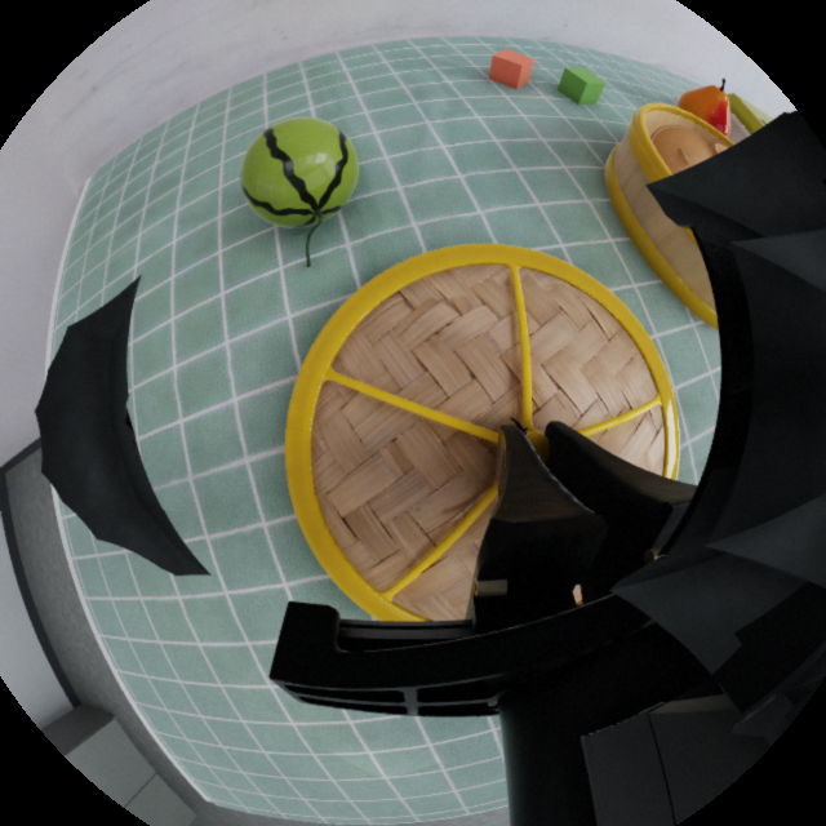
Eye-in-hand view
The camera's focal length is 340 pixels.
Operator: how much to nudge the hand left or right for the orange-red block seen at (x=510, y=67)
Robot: 0.050 meters to the right
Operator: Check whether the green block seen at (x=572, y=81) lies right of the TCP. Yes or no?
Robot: yes
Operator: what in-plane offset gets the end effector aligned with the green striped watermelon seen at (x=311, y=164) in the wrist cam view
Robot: 0.101 meters to the left and 0.121 meters up
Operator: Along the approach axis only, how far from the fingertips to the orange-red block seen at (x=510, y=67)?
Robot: roughly 0.234 meters
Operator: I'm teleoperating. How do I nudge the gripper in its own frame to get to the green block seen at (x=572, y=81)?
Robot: 0.119 meters to the right, 0.280 meters up and 0.236 meters forward
